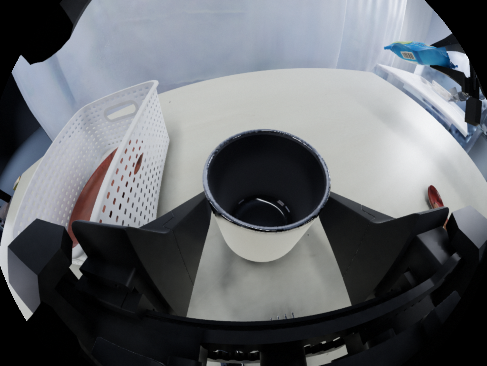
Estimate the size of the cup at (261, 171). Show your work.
Physical size ≈ 7.4 cm
Edge pixels: (244, 131), (294, 245)
Size in the image = √((294 - 244)² + (245 - 131)²) = 124 px
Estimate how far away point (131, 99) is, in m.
0.191
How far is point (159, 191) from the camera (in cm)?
18.4
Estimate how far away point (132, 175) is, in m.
0.122
